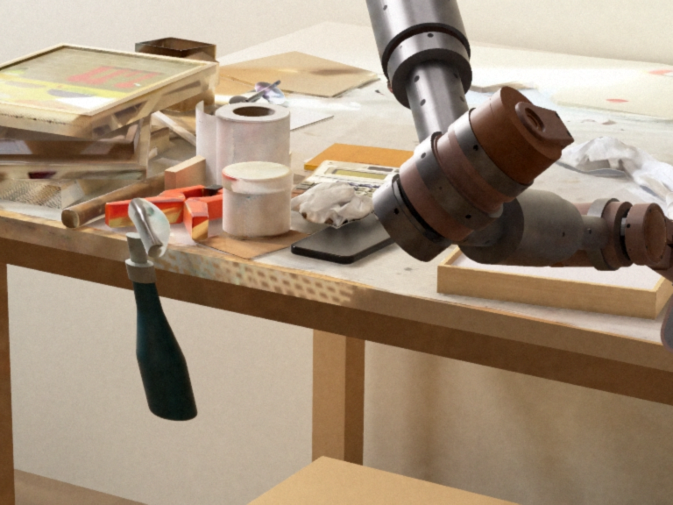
Input: What's the depth of the white crumpled cloth at <643, 167> in this frame in metres?
Output: 2.61
Input: Tell me the distance from the viewpoint to the surface at <257, 310>. Give it in metres.
Output: 2.44
Input: Which is nearer in depth, the spray bottle at <180, 400> or the surface at <528, 77>?
Output: spray bottle at <180, 400>
